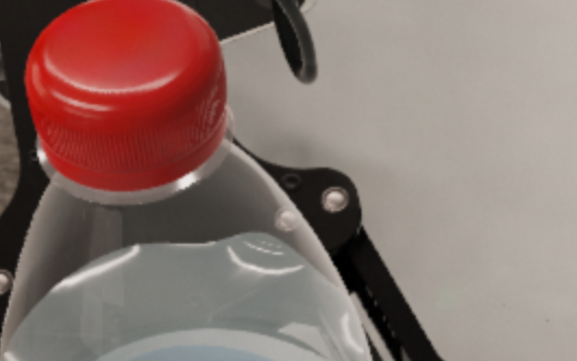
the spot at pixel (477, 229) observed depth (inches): 29.3
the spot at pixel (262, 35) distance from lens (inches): 31.8
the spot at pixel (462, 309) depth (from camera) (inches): 28.6
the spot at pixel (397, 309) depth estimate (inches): 23.2
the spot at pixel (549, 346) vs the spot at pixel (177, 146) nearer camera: spot at pixel (177, 146)
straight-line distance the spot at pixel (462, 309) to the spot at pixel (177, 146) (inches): 10.7
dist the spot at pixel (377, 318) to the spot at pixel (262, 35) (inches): 8.5
